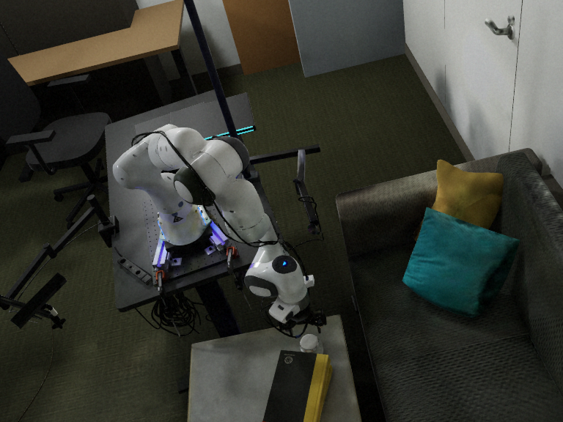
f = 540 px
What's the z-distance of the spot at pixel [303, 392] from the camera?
~164 cm
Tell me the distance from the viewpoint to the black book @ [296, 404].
~162 cm
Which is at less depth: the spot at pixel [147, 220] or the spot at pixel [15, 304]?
the spot at pixel [15, 304]
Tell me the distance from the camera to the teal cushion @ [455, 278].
~178 cm
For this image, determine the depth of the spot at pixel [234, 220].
~139 cm
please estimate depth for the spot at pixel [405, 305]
~190 cm
